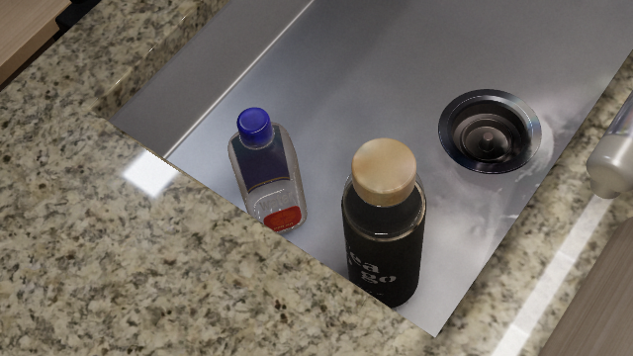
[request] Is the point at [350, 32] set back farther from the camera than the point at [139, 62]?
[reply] Yep
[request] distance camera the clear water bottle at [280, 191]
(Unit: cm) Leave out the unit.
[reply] 72.3
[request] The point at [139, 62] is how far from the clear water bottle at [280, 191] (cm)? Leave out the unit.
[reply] 18.4
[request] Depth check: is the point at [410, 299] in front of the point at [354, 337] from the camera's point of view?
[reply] Nope
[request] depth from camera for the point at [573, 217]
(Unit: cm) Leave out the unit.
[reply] 61.0
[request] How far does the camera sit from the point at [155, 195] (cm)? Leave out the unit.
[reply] 65.0
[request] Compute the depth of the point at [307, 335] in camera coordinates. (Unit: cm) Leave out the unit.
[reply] 57.8
